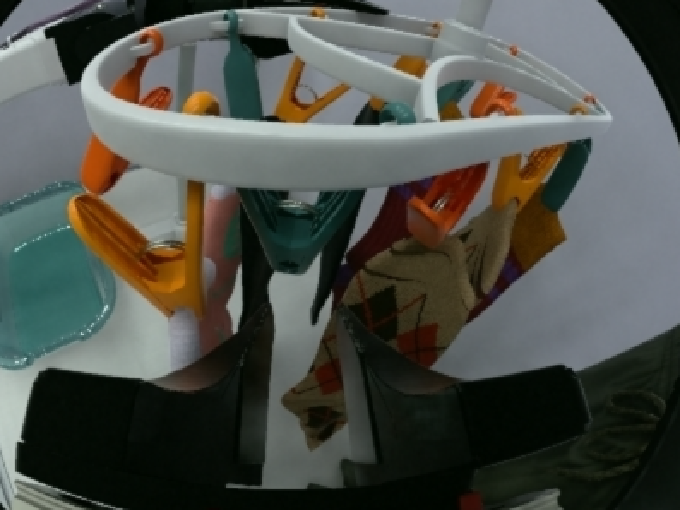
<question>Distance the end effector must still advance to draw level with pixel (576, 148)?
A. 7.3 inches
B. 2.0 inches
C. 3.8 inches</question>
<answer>B. 2.0 inches</answer>
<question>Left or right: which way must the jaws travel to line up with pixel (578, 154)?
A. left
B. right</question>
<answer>B. right</answer>
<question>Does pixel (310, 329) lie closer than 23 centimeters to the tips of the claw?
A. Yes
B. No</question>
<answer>B. No</answer>
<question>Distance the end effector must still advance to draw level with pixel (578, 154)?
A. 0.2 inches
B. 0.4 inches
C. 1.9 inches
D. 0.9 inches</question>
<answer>C. 1.9 inches</answer>
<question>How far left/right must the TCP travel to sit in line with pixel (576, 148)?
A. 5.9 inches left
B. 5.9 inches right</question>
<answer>B. 5.9 inches right</answer>
